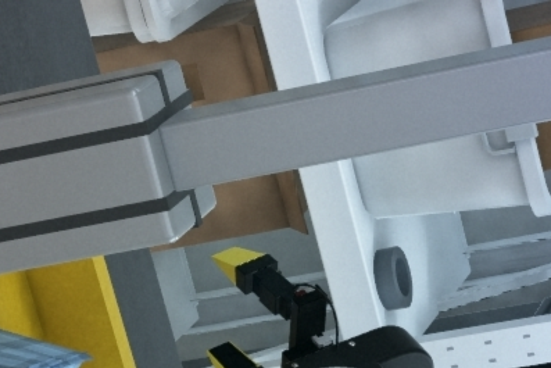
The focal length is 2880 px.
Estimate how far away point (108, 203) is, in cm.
124.2
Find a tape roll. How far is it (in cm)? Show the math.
Position in the image: (399, 272)
Endpoints: (386, 247), (399, 309)
Apparent size = sqrt((399 - 386)**2 + (309 - 247)**2) = 63 px
Real size ~ 8.0 cm
Depth = focal length * real size / apparent size = 2880 * 8.0 / 63 = 365.7 cm
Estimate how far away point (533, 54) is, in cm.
117.6
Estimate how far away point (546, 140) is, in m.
3.569
